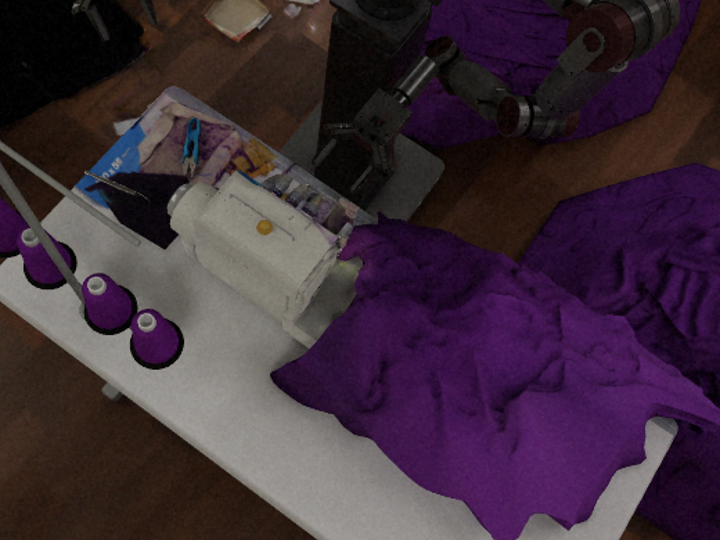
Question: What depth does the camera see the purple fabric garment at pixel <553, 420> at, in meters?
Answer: Approx. 1.36 m.

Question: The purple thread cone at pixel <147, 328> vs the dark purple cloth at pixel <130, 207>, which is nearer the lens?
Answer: The purple thread cone.

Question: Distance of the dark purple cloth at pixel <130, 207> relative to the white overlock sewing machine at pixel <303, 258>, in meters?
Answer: Approx. 0.43 m.

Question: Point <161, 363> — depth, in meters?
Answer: Approx. 1.32 m.

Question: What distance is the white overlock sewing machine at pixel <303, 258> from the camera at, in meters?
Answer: Approx. 1.33 m.

